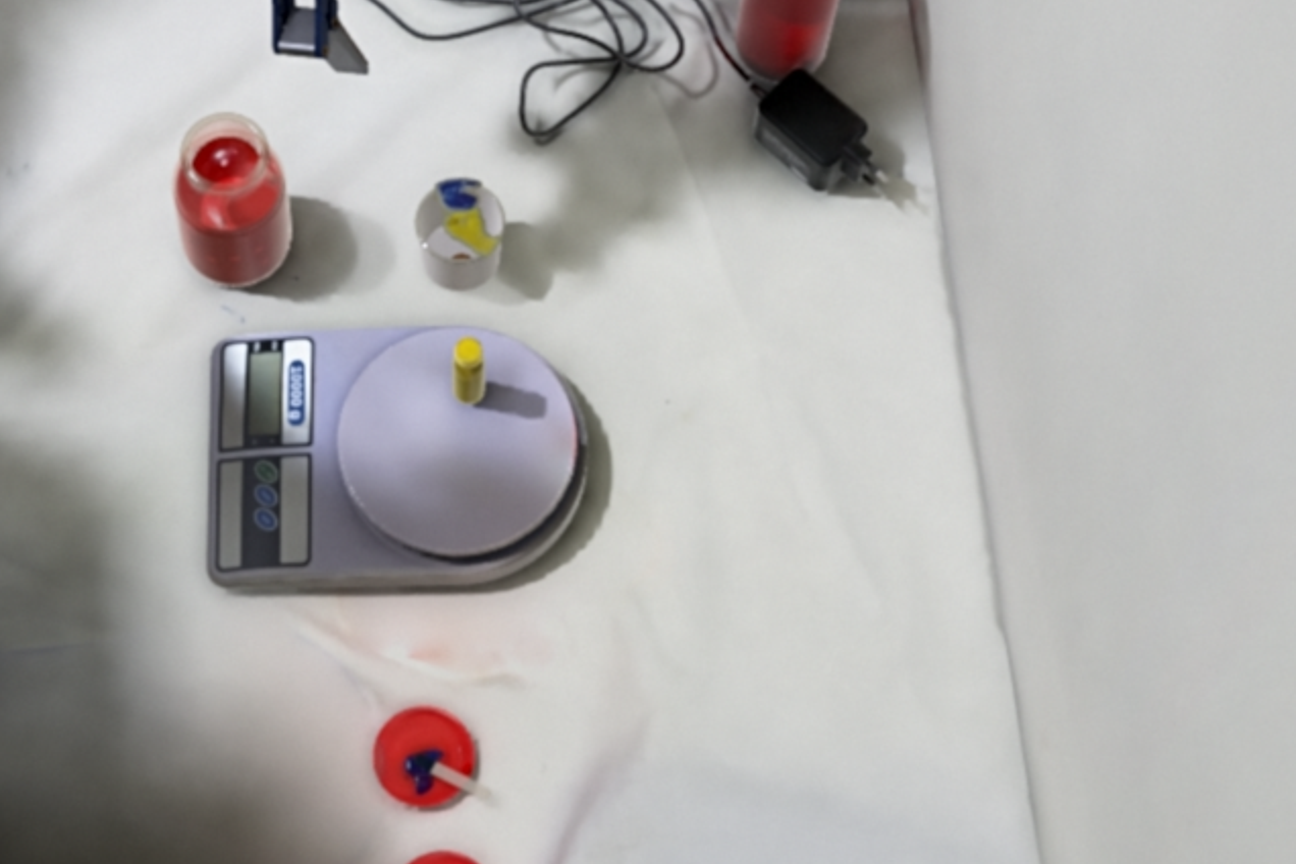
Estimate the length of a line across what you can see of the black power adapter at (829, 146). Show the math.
True span ≈ 10.0 cm
Edge pixels: (764, 89), (884, 195)
Span in the image = √((884 - 764)² + (195 - 89)²) = 160 px
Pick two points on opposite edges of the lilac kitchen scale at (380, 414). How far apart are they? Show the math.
True span ≈ 23.0 cm
Edge pixels: (208, 460), (586, 452)
Span in the image = √((586 - 208)² + (460 - 452)²) = 378 px
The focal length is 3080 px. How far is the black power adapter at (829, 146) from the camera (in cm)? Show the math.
Depth = focal length · true span / span in the image = 3080 · 10.0 / 160 = 192.5 cm
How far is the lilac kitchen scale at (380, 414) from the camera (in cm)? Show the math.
Depth = focal length · true span / span in the image = 3080 · 23.0 / 378 = 187.4 cm
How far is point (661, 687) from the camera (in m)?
1.82
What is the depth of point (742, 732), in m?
1.81
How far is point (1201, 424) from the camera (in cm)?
135.8
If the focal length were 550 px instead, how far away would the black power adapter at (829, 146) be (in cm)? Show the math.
Depth = focal length · true span / span in the image = 550 · 10.0 / 160 = 34.4 cm
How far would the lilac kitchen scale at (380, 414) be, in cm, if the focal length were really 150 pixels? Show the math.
Depth = focal length · true span / span in the image = 150 · 23.0 / 378 = 9.1 cm
